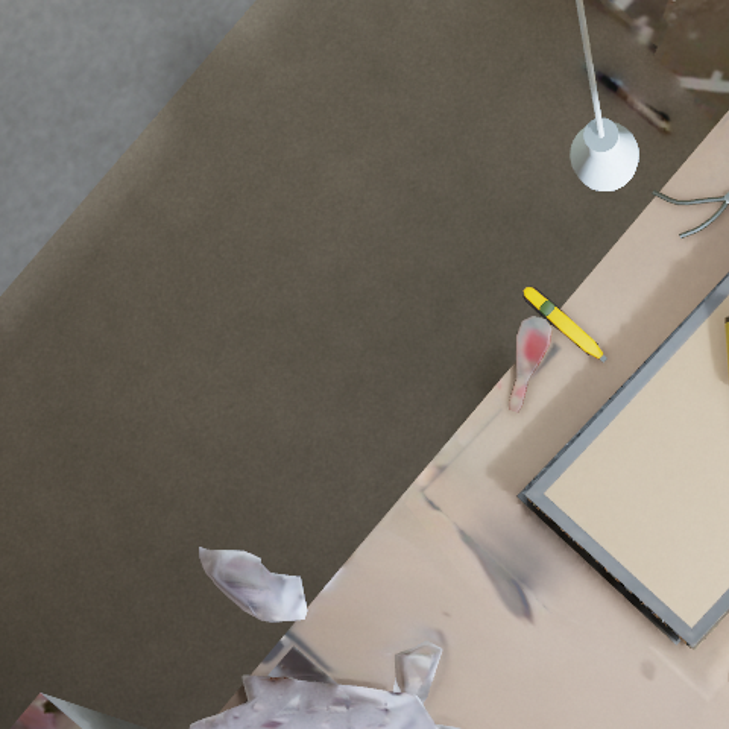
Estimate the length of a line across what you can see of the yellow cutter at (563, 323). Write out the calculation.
Physical size ≈ 14.5 cm
Edge pixels: (525, 290), (605, 360)
Size in the image = √((605 − 525)² + (360 − 290)²) = 106 px
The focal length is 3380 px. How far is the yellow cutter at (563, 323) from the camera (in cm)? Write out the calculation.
Depth = focal length × physical size ÷ size in the image = 3380 × 14.5 ÷ 106 = 462.4 cm
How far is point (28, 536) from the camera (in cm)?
553.5
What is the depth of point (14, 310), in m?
5.60
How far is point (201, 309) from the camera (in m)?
5.58
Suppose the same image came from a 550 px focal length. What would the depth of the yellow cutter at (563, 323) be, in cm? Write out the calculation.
Depth = focal length × physical size ÷ size in the image = 550 × 14.5 ÷ 106 = 75.2 cm
